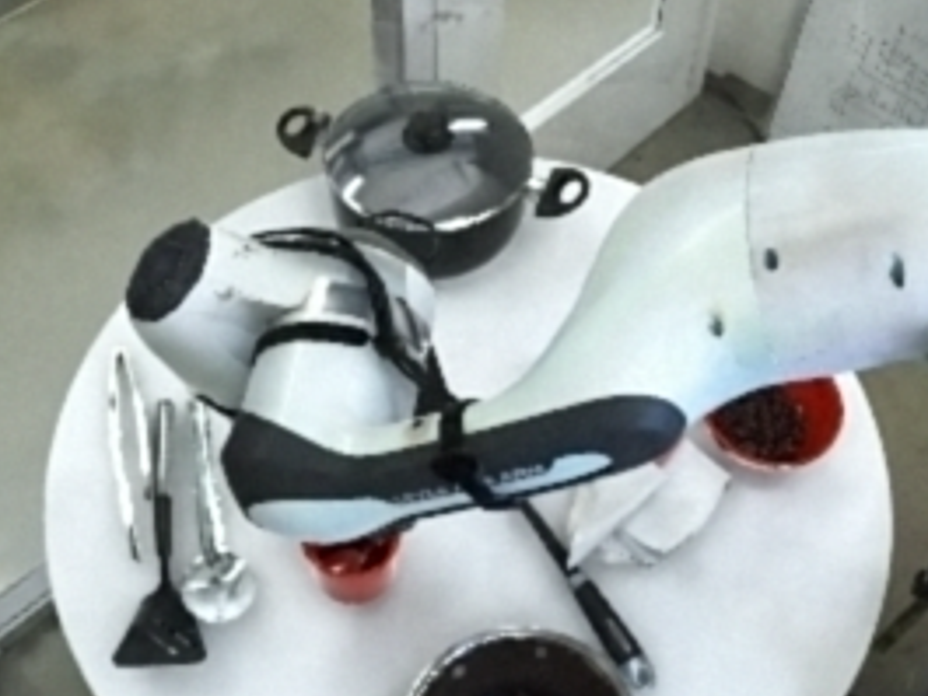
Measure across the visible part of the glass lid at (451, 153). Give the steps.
Real span ≈ 24.2 cm
Edges: (322, 153), (531, 153)
Span in pixels = 531 − 322 = 209 px
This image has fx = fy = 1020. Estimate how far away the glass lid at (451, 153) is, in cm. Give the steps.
Distance = focal length × real span / span in pixels = 1020 × 24.2 / 209 = 118.1 cm
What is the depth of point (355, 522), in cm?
52.3
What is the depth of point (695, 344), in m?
0.42
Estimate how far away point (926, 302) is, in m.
0.36
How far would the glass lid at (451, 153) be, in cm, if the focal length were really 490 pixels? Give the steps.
Distance = focal length × real span / span in pixels = 490 × 24.2 / 209 = 56.7 cm
